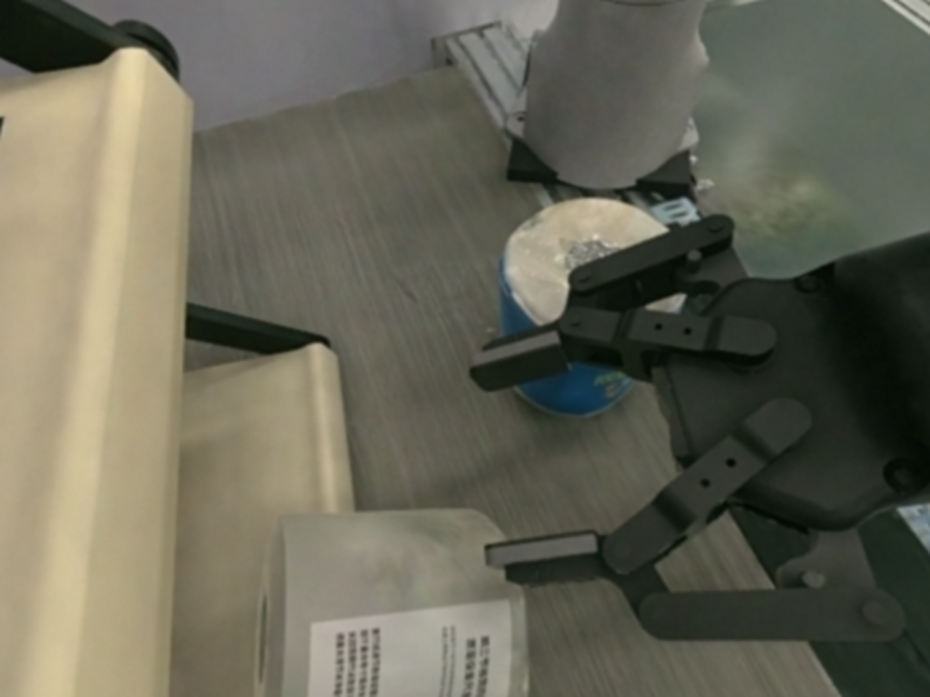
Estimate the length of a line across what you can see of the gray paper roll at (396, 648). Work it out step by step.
Physical size ≈ 12.8 cm
Endpoints: (256, 652), (527, 645)
Apparent size = sqrt((527 - 256)^2 + (652 - 645)^2) = 271 px
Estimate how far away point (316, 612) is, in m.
0.183
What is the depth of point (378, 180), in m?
0.477
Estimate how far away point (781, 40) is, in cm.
55.5
